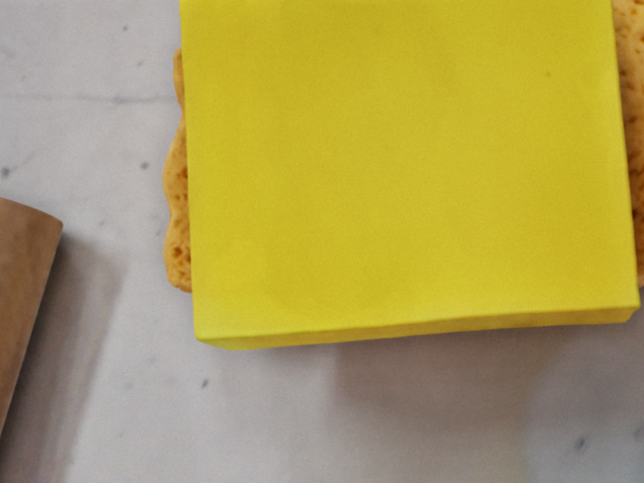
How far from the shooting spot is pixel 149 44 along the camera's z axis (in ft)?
1.036

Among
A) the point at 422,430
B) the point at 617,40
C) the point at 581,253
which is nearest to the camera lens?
the point at 581,253

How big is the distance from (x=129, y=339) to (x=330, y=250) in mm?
83

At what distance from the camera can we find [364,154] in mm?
241

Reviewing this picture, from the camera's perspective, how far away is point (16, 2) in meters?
0.323

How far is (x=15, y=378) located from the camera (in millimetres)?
289

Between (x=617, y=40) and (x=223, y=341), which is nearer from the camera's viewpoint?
(x=223, y=341)

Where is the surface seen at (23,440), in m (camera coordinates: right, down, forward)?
(-0.072, 0.048, 0.301)

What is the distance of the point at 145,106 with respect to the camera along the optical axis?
0.313 meters

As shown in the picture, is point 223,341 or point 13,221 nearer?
point 223,341

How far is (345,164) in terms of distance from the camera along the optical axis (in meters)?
0.241

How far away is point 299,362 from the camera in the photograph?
0.971 ft

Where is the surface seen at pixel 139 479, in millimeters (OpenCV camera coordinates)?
(-43, 56, 296)

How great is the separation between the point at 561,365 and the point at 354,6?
9.9 centimetres

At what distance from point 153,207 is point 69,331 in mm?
36

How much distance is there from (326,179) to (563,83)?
4.9cm

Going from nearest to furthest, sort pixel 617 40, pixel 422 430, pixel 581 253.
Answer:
1. pixel 581 253
2. pixel 617 40
3. pixel 422 430

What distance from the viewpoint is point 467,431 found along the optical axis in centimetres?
28.8

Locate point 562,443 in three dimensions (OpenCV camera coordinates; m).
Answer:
(0.055, 0.046, 0.285)

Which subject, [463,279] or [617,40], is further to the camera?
[617,40]

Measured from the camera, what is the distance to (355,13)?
0.245 m

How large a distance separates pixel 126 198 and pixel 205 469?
0.227ft

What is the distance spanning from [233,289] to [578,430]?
9.5cm
